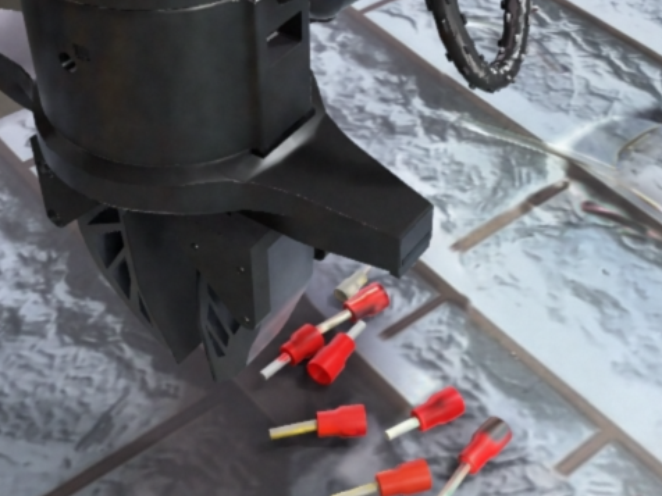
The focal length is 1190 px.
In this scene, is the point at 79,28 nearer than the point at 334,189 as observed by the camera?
Yes

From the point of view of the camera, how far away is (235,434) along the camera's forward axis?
0.410 m

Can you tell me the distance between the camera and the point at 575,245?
1.548 ft

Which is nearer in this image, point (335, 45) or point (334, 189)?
point (334, 189)

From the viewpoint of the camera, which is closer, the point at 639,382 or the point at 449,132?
the point at 639,382

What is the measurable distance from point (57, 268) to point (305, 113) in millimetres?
198

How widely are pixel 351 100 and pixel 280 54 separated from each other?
26.2 cm

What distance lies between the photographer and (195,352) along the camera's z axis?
0.436 meters

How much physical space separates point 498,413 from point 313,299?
0.085 m

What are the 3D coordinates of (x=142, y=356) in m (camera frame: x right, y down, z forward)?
(-0.068, 0.039, 0.435)

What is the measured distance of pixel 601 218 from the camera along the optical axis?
19.00 inches

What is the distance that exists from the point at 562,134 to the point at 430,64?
7.6 cm

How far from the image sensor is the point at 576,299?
451mm

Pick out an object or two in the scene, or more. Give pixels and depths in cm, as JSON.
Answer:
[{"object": "red ferrule", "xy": [334, 352], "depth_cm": 42.1}]

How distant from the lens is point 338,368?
420mm

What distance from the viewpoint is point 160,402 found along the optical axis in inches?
16.53

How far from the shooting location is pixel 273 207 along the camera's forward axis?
29.4cm

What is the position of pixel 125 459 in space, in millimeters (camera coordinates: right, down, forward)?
(-68, 70, 403)
